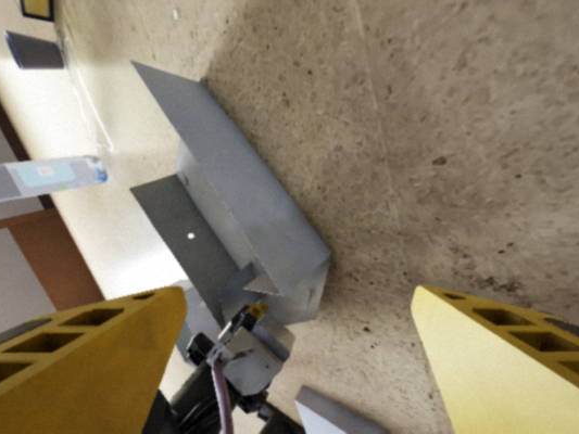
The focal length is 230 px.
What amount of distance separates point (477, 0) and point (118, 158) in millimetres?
750

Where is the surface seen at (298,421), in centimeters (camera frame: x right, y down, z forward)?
(2.2, 43.0, 48.2)

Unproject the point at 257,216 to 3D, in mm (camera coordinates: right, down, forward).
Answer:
(-29, 0, 232)

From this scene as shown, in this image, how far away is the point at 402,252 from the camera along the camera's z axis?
0.202m

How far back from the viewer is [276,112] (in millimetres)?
241

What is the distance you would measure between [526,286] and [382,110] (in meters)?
0.163

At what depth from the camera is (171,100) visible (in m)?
0.247

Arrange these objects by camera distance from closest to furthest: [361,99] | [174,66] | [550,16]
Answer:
[550,16] → [361,99] → [174,66]

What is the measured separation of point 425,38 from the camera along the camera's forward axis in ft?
0.467

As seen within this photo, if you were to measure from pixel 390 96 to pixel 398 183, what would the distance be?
6.7cm

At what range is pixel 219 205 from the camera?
0.373 metres

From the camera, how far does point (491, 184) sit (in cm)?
14.4

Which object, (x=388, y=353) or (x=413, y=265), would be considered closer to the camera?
(x=413, y=265)

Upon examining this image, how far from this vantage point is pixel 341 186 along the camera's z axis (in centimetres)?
22.0

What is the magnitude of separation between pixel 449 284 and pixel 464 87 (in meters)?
0.148

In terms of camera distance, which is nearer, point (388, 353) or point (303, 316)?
point (303, 316)

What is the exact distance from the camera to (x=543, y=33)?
0.362 ft
